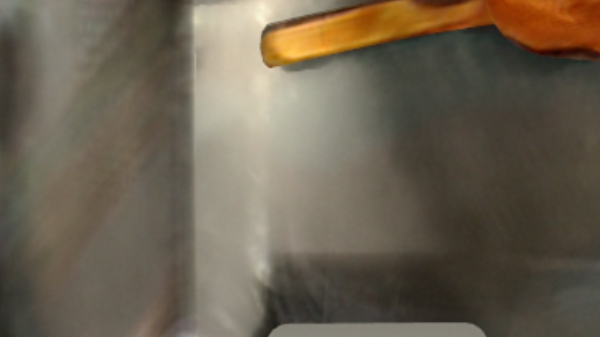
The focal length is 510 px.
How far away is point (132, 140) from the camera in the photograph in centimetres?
12.0

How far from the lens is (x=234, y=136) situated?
13.2 cm

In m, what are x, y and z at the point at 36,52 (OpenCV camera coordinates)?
(-0.048, -0.022, 0.096)

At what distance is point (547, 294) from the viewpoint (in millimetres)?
134

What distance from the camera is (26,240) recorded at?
0.101 metres

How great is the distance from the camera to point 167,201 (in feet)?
0.435

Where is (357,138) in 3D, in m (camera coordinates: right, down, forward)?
(0.015, -0.008, 0.129)

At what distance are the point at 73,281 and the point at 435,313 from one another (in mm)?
87

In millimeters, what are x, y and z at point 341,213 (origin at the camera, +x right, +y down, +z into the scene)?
(11, 11, 134)

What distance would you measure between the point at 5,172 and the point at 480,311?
0.372 ft

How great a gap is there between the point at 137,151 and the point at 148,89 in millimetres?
14

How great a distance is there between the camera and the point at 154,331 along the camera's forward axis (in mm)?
136

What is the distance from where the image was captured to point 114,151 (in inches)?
4.56

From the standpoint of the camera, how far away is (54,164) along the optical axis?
0.340 feet

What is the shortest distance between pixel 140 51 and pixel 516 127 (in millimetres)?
93

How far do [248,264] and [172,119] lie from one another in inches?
1.68

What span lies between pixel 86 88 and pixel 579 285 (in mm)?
128

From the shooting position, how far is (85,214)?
0.112m
